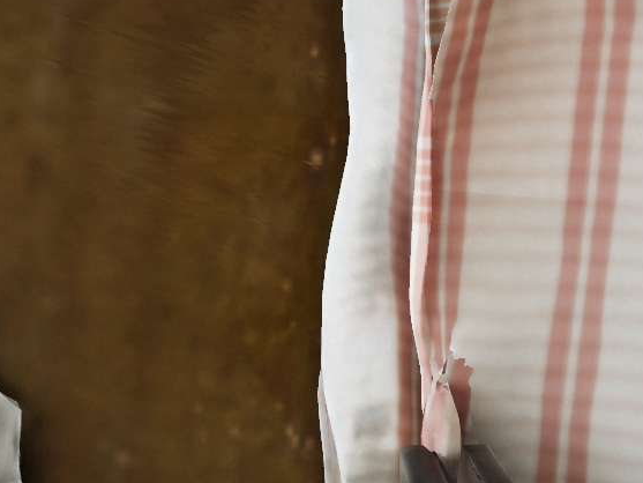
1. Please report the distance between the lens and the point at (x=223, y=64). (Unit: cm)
approx. 18.5 centimetres
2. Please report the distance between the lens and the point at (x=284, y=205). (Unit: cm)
approx. 19.0 centimetres
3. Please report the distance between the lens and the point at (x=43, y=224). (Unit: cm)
approx. 18.8 centimetres
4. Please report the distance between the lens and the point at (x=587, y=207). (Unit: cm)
approx. 15.9 centimetres
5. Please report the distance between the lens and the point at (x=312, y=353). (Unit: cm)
approx. 19.5 centimetres
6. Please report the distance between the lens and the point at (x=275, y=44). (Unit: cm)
approx. 18.5 centimetres
